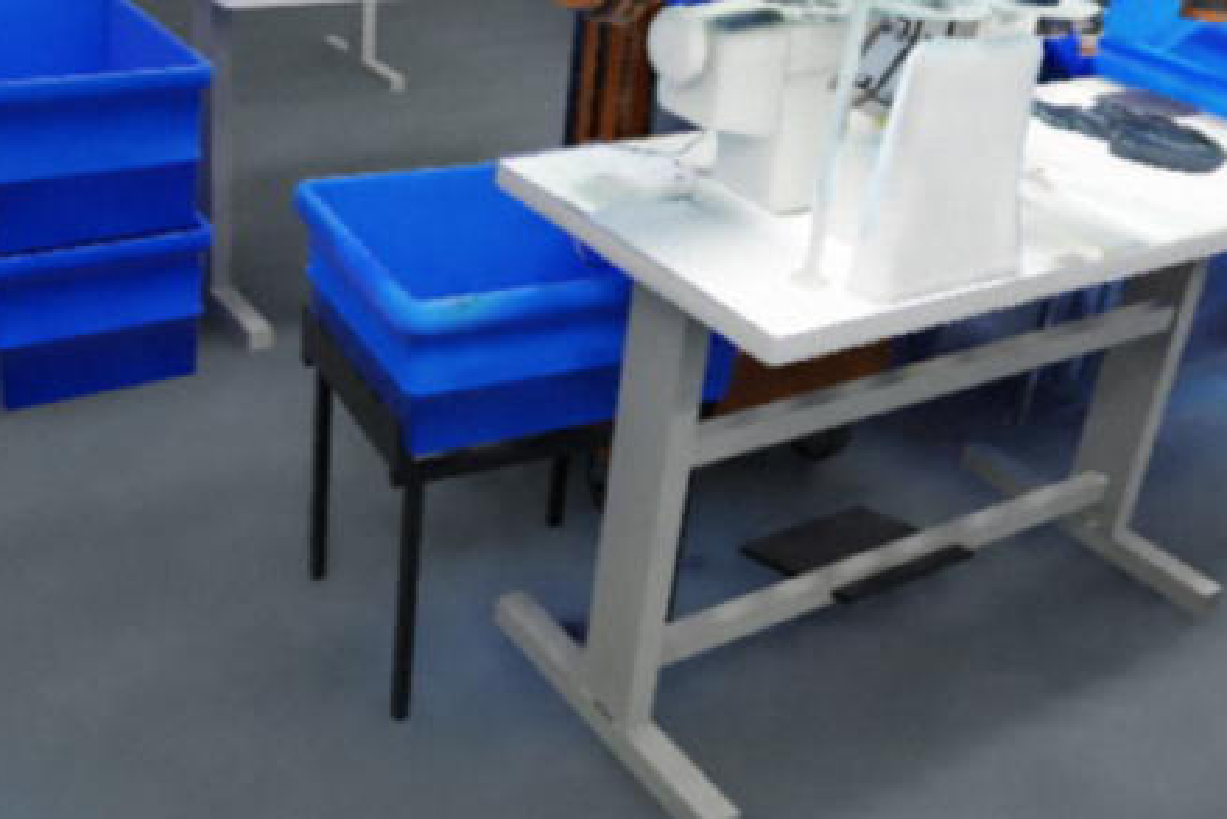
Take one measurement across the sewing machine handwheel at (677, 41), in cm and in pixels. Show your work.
Actual size: about 8.6 cm
Endpoints: (677, 5), (677, 83)
Size in pixels = 83 - 5 = 78 px
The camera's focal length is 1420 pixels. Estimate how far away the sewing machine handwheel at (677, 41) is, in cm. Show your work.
Distance from the camera = focal length * actual size / size in pixels = 1420 * 8.6 / 78 = 156.6 cm
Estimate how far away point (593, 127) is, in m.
2.47
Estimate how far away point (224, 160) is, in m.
2.80
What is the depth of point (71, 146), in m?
2.34
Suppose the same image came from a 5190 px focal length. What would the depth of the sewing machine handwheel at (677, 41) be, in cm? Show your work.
Distance from the camera = focal length * actual size / size in pixels = 5190 * 8.6 / 78 = 572.2 cm
